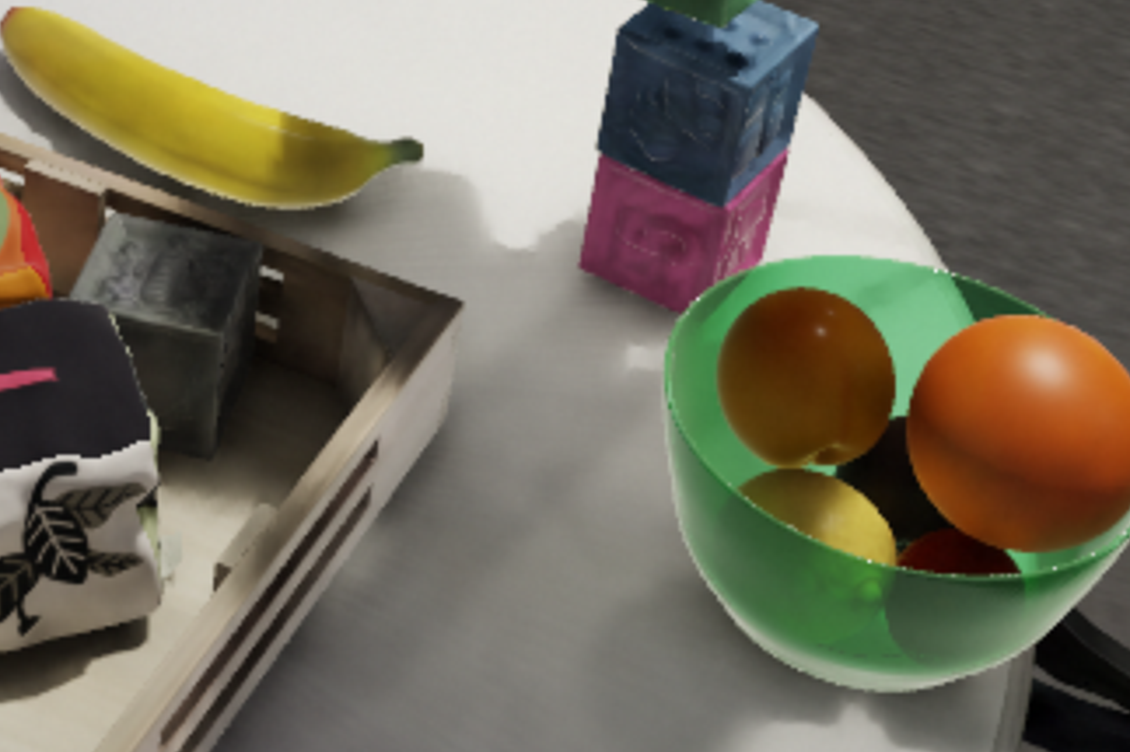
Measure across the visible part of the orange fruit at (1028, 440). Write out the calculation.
Real size ~ 7.1 cm
Edge pixels: (1028, 314), (1028, 551)
Apparent size = 551 - 314 = 237 px
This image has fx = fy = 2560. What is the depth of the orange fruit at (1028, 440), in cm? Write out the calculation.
Distance = focal length * real size / apparent size = 2560 * 7.1 / 237 = 76.7 cm
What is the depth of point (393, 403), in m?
0.81
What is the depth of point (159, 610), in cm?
79.4
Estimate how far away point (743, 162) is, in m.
0.91
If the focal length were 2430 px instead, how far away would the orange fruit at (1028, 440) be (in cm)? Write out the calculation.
Distance = focal length * real size / apparent size = 2430 * 7.1 / 237 = 72.8 cm
